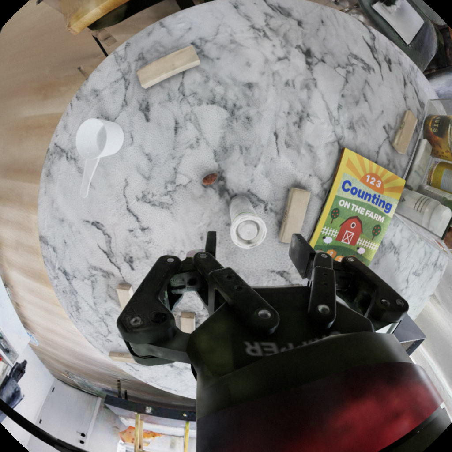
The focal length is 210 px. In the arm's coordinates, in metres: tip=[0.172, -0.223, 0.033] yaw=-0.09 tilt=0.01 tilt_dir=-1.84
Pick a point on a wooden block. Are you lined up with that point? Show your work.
Wooden block: at (301, 195)
Going straight down, the gripper lands at: (249, 230)
Error right in the image ~ 0.078 m
Error up in the image ~ 0.020 m
Image right, in the arm's axes = (cos(yaw), sin(yaw)) = (cos(-0.09), sin(-0.09)) = (0.996, -0.090)
Image up, in the arm's axes = (-sin(yaw), cos(yaw)) = (0.090, 0.996)
Move = error right * image right + error up * image up = 0.078 * (0.996, -0.090) + 0.020 * (0.090, 0.996) = (0.079, 0.013) m
New position = tip + move = (0.172, -0.223) + (0.079, 0.013) = (0.251, -0.210) m
Length of the move = sqrt(0.079**2 + 0.013**2) = 0.080 m
Lined up (within 0.02 m)? 0.080 >= 0.02, so no
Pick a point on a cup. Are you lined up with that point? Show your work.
Cup: at (110, 141)
Going straight down, the gripper lands at: (249, 230)
Error right in the image ~ -0.153 m
Error up in the image ~ 0.084 m
Image right, in the arm's axes = (cos(yaw), sin(yaw)) = (cos(-0.09), sin(-0.09)) = (0.996, -0.090)
Image up, in the arm's axes = (-sin(yaw), cos(yaw)) = (0.090, 0.996)
Move = error right * image right + error up * image up = -0.153 * (0.996, -0.090) + 0.084 * (0.090, 0.996) = (-0.145, 0.097) m
New position = tip + move = (0.172, -0.223) + (-0.145, 0.097) = (0.027, -0.126) m
Length of the move = sqrt((-0.145)**2 + 0.097**2) = 0.174 m
Lined up (within 0.02 m)? 0.174 >= 0.02, so no
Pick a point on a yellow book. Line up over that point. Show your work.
Yellow book: at (355, 230)
Going straight down, the gripper lands at: (249, 230)
Error right in the image ~ 0.185 m
Error up in the image ~ -0.028 m
Image right, in the arm's axes = (cos(yaw), sin(yaw)) = (cos(-0.09), sin(-0.09)) = (0.996, -0.090)
Image up, in the arm's axes = (-sin(yaw), cos(yaw)) = (0.090, 0.996)
Move = error right * image right + error up * image up = 0.185 * (0.996, -0.090) + (-0.028) * (0.090, 0.996) = (0.182, -0.045) m
New position = tip + move = (0.172, -0.223) + (0.182, -0.045) = (0.354, -0.268) m
Length of the move = sqrt(0.182**2 + (-0.045)**2) = 0.187 m
Lined up to begin with (within 0.02 m)? 0.187 >= 0.02, so no
